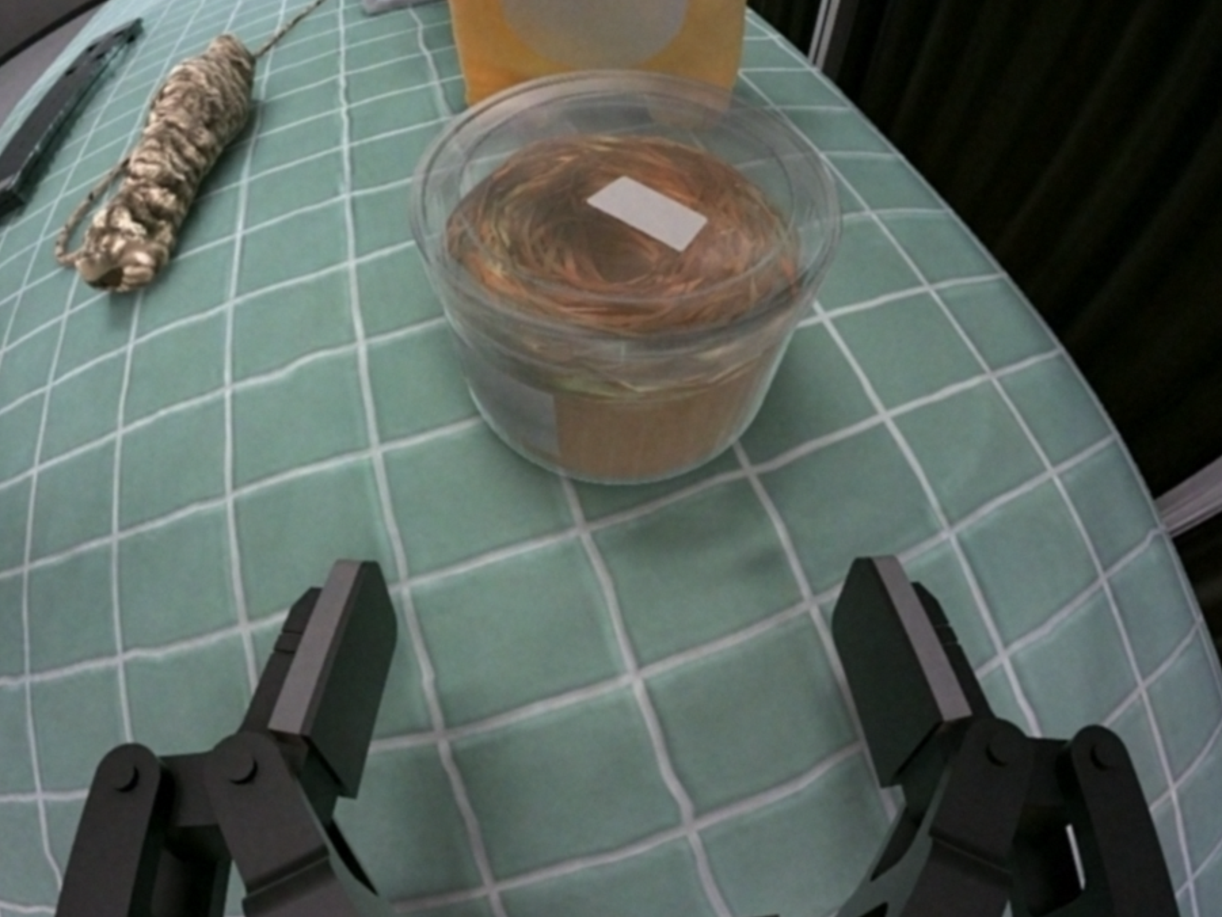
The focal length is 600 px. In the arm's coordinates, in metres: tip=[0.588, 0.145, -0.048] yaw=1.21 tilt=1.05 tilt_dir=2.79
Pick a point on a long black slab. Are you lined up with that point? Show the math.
Long black slab: pixel (3, 200)
Spot straight below the gripper: (613, 606)
Gap right in the image ≈ -0.361 m
Gap up in the image ≈ 0.195 m
Image right, in the arm's axes = (cos(yaw), sin(yaw)) = (cos(1.21), sin(1.21)) = (0.353, 0.936)
Image up, in the arm's axes = (-sin(yaw), cos(yaw)) = (-0.936, 0.353)
Move = gap right × image right + gap up × image up = -0.361 × (0.353, 0.936) + 0.195 × (-0.936, 0.353) = (-0.310, -0.269) m
Goal = tip + move = (0.588, 0.145) + (-0.310, -0.269) = (0.278, -0.124) m
Distance to move = √((-0.310)² + (-0.269)²) = 0.410 m
Lined up (within 0.02 m)? 0.410 ≥ 0.02, so no
